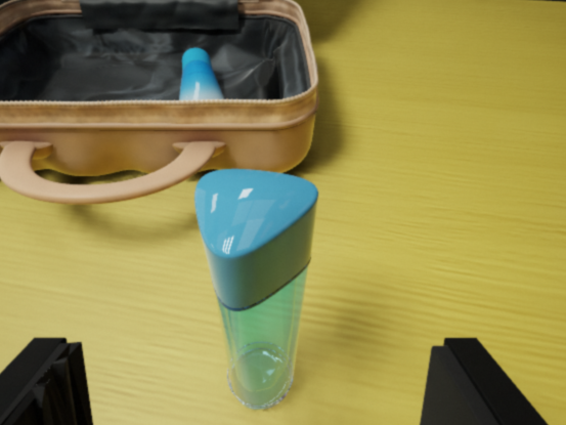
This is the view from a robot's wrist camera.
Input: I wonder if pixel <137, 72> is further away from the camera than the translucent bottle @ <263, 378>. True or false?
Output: True.
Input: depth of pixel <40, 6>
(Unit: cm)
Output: Estimated at 43.1cm.
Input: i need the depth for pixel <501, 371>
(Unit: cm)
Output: Approximately 7.5cm.
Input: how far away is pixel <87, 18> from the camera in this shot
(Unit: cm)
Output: The depth is 43.6cm.
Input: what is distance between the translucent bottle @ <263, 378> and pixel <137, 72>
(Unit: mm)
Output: I get 376mm.
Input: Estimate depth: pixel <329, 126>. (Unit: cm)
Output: 39.5cm, roughly.
